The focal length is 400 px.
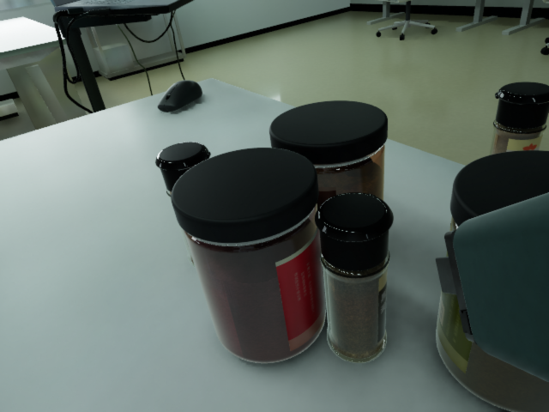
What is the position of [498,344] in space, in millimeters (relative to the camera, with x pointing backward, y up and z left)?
(-105, -37, -60)

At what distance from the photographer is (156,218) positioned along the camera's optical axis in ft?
1.431

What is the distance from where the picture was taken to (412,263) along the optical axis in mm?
327

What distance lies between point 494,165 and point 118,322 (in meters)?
0.285

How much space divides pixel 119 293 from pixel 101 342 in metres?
0.052

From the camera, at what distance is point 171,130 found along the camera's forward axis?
659mm

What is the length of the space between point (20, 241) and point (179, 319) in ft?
0.801

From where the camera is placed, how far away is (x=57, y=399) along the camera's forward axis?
0.864ft

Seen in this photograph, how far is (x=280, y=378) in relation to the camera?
255 mm

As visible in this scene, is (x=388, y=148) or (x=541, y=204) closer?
(x=541, y=204)

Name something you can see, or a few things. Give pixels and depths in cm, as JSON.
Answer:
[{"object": "black computer mouse", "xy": [179, 95], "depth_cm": 73.3}]

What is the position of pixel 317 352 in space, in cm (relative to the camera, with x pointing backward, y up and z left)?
(-26.8, -9.9, -2.9)

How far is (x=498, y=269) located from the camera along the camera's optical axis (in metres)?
0.100

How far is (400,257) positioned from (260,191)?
0.566 ft

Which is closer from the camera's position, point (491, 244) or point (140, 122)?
point (491, 244)

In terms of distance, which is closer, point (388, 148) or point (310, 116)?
point (310, 116)

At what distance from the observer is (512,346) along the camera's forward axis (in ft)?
0.323

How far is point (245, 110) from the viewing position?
697 millimetres
